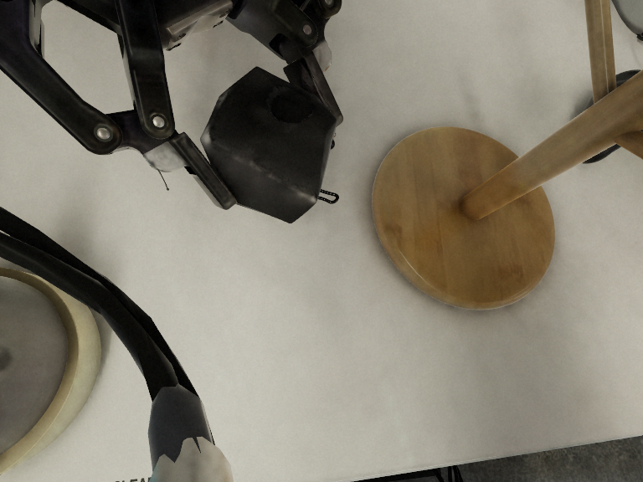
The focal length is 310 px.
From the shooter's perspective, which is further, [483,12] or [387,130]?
[483,12]

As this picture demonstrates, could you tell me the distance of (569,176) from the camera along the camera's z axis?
12.14 inches

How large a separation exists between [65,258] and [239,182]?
0.078 meters

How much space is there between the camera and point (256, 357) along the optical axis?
0.709 ft

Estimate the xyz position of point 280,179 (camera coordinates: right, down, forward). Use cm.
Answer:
(-1.8, -2.7, 14.0)

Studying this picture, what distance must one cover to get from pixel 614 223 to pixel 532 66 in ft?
0.613

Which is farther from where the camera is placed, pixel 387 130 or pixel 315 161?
pixel 387 130

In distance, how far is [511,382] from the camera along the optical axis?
240 millimetres

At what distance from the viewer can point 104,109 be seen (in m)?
0.251

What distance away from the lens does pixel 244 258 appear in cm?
23.5

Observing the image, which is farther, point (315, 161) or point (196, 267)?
point (196, 267)

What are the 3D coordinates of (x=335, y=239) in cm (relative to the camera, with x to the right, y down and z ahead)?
(1.1, -0.1, 25.0)

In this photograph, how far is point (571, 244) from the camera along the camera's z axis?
0.936ft

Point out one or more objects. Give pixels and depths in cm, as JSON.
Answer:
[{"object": "beige masking tape", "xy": [70, 315], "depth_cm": 18.4}, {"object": "small black box", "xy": [281, 133], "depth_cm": 14.1}, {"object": "wooden holder", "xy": [450, 240], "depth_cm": 25.0}]

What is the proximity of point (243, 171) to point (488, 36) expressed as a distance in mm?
360

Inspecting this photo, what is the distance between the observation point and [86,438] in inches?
7.42

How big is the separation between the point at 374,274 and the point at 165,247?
0.518 ft

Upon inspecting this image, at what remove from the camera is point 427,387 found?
229 mm
